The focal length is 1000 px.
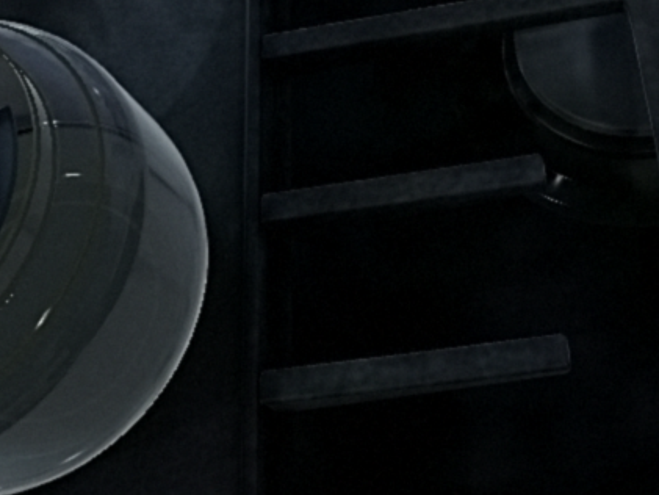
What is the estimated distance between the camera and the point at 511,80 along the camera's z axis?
351 millimetres

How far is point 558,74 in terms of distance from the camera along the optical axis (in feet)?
1.107

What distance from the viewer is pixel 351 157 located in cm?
37.1

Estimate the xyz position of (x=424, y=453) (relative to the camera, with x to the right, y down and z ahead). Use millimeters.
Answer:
(31, 66, 323)

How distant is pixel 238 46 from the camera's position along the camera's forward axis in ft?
1.135

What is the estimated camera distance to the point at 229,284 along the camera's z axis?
31.2cm

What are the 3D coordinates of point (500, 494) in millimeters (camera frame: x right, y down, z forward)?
(54, 77, 311)

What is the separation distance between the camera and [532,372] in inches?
10.64

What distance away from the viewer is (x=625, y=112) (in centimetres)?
32.5

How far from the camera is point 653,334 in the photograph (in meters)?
0.315

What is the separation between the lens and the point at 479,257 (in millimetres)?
342

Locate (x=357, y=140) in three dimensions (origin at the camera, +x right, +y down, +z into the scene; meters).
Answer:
(0.011, -0.041, 0.373)
